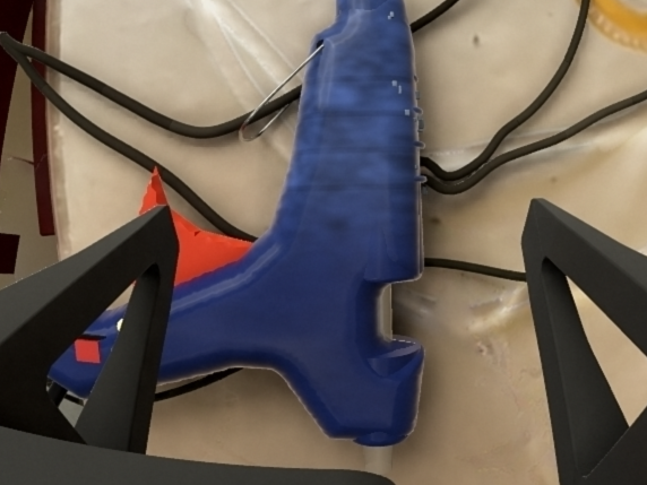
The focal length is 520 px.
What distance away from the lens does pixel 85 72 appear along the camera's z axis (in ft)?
0.655

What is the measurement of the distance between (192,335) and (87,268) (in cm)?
9.4

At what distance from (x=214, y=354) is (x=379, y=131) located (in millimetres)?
94

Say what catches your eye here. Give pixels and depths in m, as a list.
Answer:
- black power cord (423, 159): 0.195 m
- blue hot glue gun (360, 154): 0.166 m

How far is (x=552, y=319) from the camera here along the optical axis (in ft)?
0.339

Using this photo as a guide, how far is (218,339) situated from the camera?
174 millimetres

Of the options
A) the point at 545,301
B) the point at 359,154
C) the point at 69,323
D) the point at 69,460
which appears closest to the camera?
the point at 69,460

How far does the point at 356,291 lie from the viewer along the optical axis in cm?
17.0

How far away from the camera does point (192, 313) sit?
174mm

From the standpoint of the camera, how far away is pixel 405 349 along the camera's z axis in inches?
7.11

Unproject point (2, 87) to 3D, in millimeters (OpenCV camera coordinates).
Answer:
(-321, -143, 434)

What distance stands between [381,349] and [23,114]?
44.23 inches

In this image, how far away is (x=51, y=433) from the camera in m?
0.072

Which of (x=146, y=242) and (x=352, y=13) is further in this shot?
(x=352, y=13)

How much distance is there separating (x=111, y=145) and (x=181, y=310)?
0.254 ft

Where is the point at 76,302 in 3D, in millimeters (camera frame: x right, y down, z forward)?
(-41, 11, 80)

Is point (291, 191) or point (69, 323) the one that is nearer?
point (69, 323)

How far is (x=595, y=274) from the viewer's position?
0.271 ft
